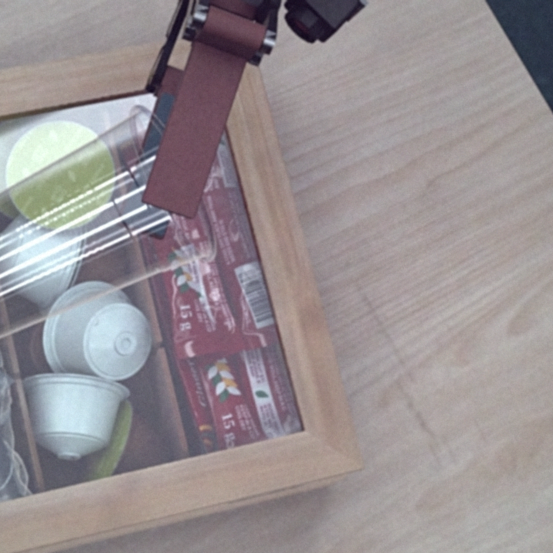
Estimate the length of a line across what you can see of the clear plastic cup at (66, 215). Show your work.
Physical span ≈ 5.5 cm
Endpoints: (41, 168), (109, 293)
Span in pixels = √((109 - 41)² + (293 - 168)²) = 142 px
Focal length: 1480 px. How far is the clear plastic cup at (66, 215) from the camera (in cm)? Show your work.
Distance = focal length · physical span / span in pixels = 1480 · 5.5 / 142 = 57.3 cm
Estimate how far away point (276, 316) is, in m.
0.716
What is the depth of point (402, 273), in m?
0.820
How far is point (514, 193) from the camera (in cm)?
84.1
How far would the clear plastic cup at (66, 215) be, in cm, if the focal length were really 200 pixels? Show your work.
Distance = focal length · physical span / span in pixels = 200 · 5.5 / 142 = 7.7 cm
